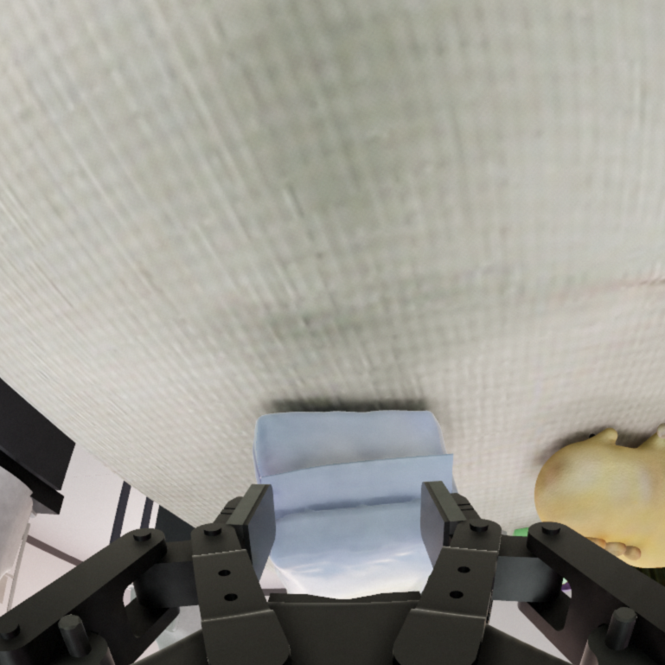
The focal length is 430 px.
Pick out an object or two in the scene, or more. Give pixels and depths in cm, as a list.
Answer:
- yellow plush toy (645, 507): 22.7 cm

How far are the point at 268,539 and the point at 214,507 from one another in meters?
0.281

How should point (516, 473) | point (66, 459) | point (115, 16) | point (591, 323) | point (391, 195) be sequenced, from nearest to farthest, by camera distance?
point (115, 16) → point (391, 195) → point (591, 323) → point (516, 473) → point (66, 459)

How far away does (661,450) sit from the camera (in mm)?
261

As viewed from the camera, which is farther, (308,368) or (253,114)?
(308,368)

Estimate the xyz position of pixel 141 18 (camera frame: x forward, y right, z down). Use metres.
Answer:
(0.108, -0.064, -0.104)

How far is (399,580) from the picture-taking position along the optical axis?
210 millimetres

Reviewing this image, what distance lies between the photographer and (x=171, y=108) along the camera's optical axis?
13.3 cm

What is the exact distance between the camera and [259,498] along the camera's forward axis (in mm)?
129

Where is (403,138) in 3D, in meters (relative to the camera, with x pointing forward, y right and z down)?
(0.141, 0.024, -0.068)

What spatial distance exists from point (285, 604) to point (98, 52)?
0.564ft

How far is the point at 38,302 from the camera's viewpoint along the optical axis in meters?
0.196

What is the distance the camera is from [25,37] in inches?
4.12

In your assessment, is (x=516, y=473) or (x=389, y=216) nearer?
(x=389, y=216)

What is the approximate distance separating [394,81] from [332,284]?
0.091m

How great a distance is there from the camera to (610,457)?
245 millimetres

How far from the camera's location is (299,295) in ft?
0.639

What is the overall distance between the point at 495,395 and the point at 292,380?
0.120 metres
